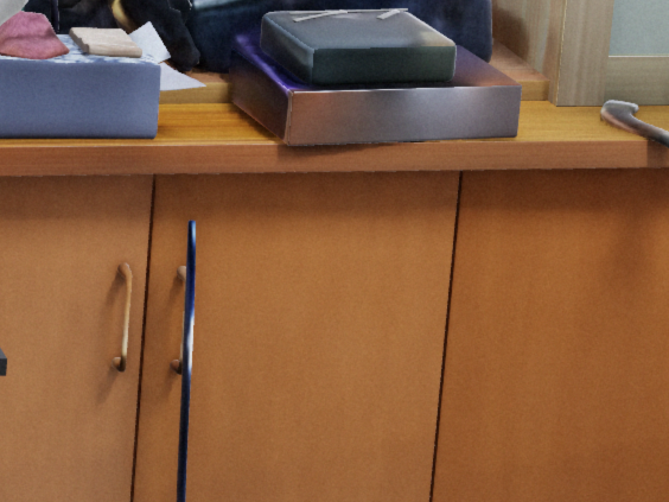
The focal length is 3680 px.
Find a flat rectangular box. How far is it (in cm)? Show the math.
Pixel: (313, 109)
Edges: (231, 96), (521, 94)
Span in pixels = √((521 - 231)² + (96 - 94)²) = 290 px
Actual span ≈ 33.1 cm
Depth = focal length × actual span / span in pixels = 3680 × 33.1 / 290 = 420.0 cm
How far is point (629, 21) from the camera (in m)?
4.317
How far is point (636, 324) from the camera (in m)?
4.308
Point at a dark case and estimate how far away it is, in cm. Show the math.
Pixel: (332, 40)
Edges: (261, 49), (455, 45)
Span in pixels = √((455 - 261)² + (49 - 45)²) = 194 px
Actual span ≈ 22.6 cm
Depth = focal length × actual span / span in pixels = 3680 × 22.6 / 194 = 428.7 cm
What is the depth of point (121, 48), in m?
4.034
